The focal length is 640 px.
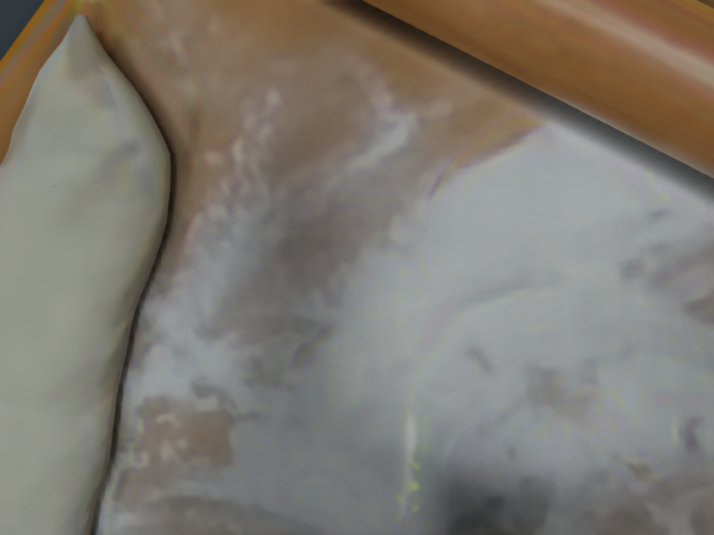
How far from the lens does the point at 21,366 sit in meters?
0.161

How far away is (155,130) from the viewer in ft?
0.501

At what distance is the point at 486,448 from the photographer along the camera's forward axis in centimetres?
16.0

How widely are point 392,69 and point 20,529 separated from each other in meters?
0.158

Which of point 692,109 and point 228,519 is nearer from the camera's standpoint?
point 692,109

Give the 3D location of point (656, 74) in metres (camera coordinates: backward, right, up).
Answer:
(-0.110, 0.052, 0.033)

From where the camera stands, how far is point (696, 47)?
0.108 meters

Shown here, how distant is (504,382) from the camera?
0.509 ft

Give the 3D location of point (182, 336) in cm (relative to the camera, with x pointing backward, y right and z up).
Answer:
(-17.6, -4.8, -1.9)

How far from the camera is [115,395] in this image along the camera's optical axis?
0.177 metres

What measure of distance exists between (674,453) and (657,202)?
59 mm

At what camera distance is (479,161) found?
145 millimetres

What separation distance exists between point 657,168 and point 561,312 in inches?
1.48

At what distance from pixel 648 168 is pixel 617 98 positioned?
0.090 ft

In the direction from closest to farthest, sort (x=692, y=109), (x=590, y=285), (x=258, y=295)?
(x=692, y=109), (x=590, y=285), (x=258, y=295)

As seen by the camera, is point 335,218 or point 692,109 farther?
point 335,218

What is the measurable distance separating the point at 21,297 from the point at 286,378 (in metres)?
0.069

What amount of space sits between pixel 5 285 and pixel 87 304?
21 millimetres

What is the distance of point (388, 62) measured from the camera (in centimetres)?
14.5

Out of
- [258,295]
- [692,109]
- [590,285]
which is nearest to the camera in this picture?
[692,109]

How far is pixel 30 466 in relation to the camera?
0.169 m

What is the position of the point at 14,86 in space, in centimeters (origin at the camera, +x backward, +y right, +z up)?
(-17.1, -9.2, 4.9)
